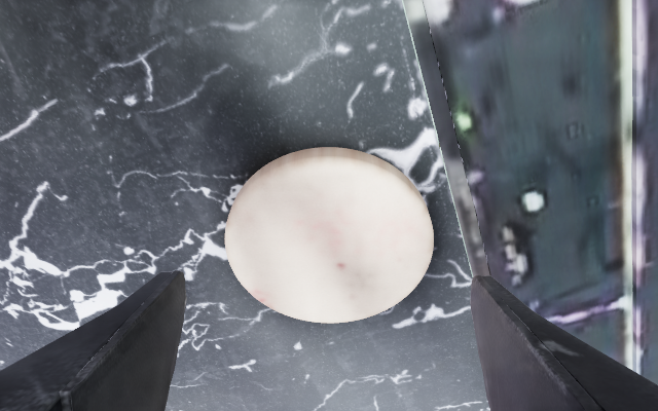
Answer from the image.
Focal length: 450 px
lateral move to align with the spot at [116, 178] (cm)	left by 9
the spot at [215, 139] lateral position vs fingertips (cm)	left by 4
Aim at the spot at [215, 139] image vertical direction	up
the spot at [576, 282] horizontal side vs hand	right
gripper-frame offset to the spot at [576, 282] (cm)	right by 12; down by 2; forward by 7
